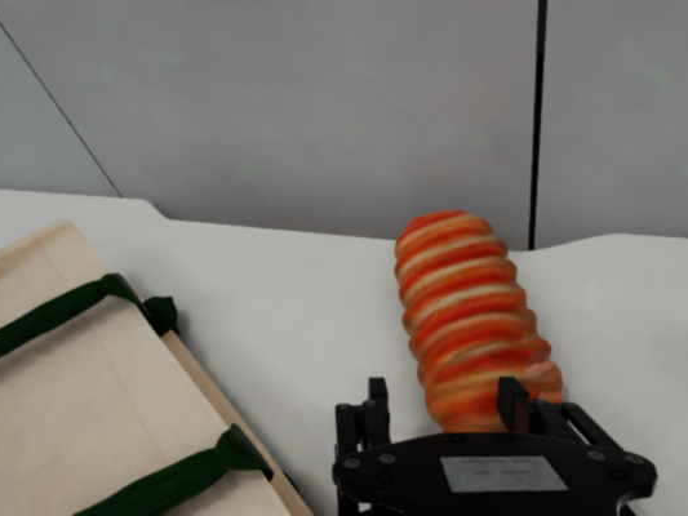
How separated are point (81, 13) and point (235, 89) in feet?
0.402

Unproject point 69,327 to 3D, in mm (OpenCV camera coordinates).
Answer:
(-153, 39, 264)

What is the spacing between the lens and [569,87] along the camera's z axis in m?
0.241

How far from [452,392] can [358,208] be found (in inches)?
7.71

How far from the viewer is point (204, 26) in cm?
30.4

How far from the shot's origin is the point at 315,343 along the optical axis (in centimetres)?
28.2

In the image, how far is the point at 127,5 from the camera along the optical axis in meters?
0.317

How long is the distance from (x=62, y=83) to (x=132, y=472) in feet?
1.141

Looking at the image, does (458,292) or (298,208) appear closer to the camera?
(458,292)

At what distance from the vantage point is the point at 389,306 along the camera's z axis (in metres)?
0.289

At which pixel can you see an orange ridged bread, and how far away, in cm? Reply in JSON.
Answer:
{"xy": [478, 330], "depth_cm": 21.9}

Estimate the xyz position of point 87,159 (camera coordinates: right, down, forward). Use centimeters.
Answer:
(-25.2, -9.7, 46.4)

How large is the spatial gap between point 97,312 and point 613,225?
319mm

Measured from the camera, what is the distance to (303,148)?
1.132 feet

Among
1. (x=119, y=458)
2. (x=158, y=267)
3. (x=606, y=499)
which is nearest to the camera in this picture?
(x=606, y=499)

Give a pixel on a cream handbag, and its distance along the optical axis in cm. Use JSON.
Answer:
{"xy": [185, 481], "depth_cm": 16.0}

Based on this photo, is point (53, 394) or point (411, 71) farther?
point (411, 71)

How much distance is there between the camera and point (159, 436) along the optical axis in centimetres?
19.8

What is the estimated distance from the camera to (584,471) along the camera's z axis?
122mm
